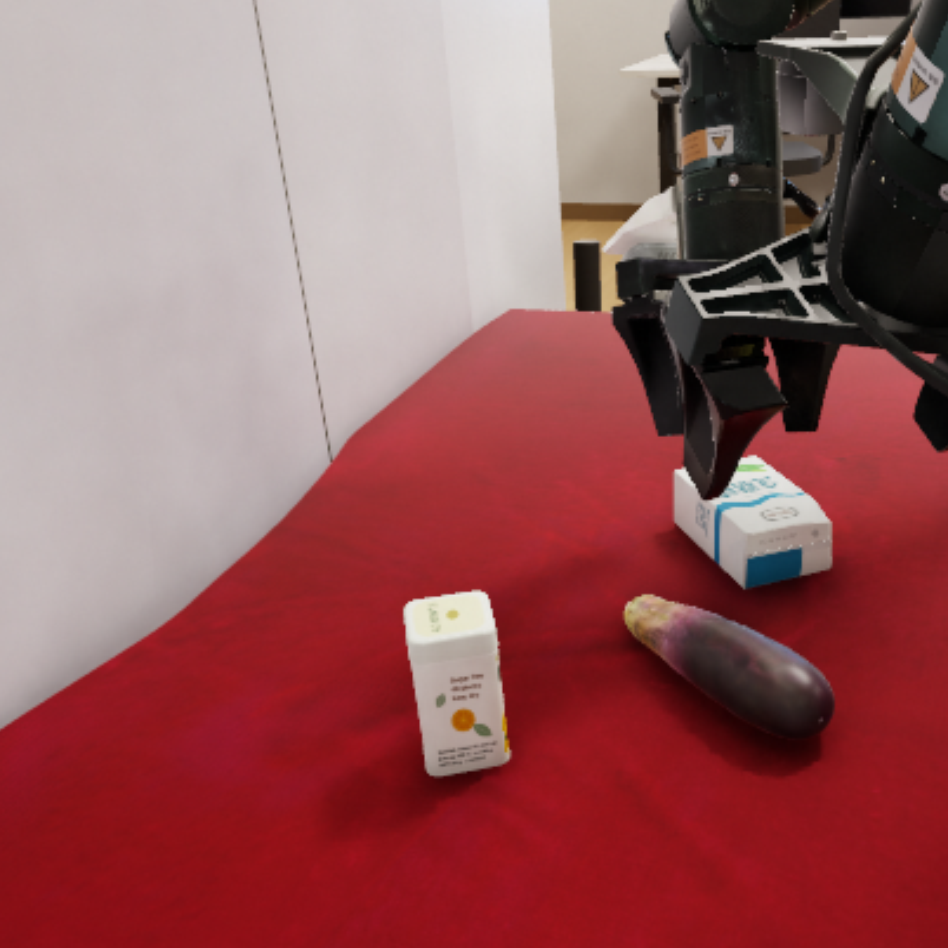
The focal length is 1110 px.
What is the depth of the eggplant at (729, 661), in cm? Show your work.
True span ≈ 4.2 cm
Edge pixels: (711, 698), (746, 627)
Apparent span = √((746 − 711)² + (698 − 627)²) = 79 px
Depth = focal length × true span / apparent span = 1110 × 4.2 / 79 = 59.0 cm
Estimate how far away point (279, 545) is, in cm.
78.6
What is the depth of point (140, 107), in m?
0.69
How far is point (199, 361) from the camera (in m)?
0.77
